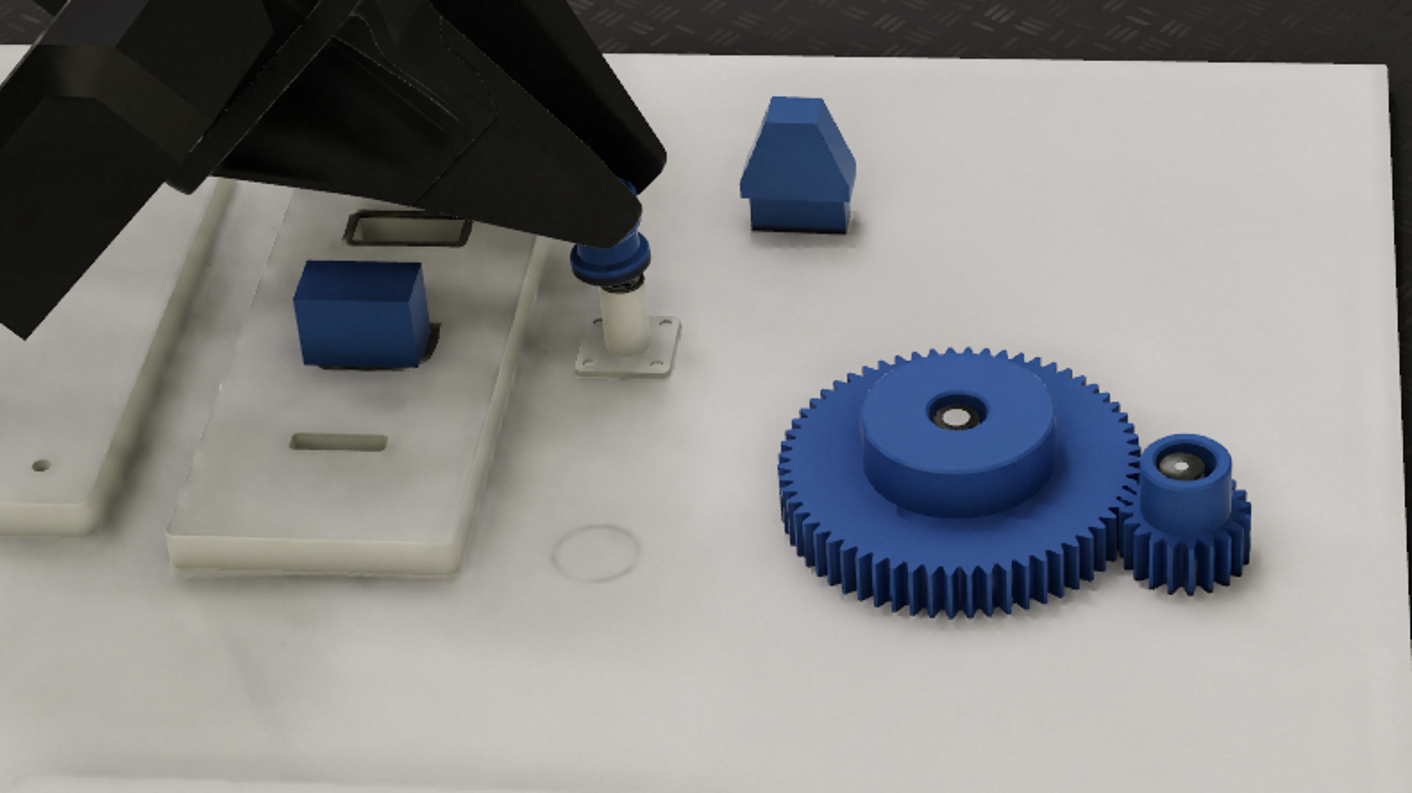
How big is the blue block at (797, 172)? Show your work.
Real size ≈ 2.7 cm
Edge pixels: (795, 231), (801, 96)
Apparent size = √((801 - 795)² + (231 - 96)²) = 135 px
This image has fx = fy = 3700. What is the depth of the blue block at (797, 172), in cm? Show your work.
Depth = focal length · real size / apparent size = 3700 · 2.7 / 135 = 74.0 cm
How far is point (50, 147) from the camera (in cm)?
56.0
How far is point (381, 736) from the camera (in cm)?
59.9
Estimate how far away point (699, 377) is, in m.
0.672
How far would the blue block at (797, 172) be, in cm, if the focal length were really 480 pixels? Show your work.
Depth = focal length · real size / apparent size = 480 · 2.7 / 135 = 9.6 cm
